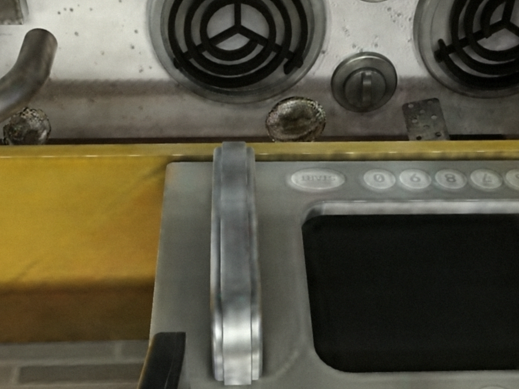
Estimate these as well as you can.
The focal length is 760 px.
Estimate how far the perforated grey plate at (429, 109) sits to the left or right of the gripper tips. Answer: right: 4.1 inches
Check whether the end effector's approach axis comes within 1.5 inches of the surface at (468, 356). Yes or no? Answer: no
After a 27 inches push forward along its pointing axis, is the end effector still shy of the tap spout at (44, 48)? Yes or no? Answer: no
In the picture from the camera on the wrist, what's the up/down difference between the tap spout at (44, 48) and the gripper's direction line? Answer: up: 1.8 inches
Compared with the jaws, is the tap spout at (44, 48) on the left or the right? Answer: left
Would you say the surface at (169, 217) is left or right of the gripper? Answer: left
If the hand keeps moving straight where it points, how far until the fingertips are level with the perforated grey plate at (429, 109)? Answer: 15.8 inches
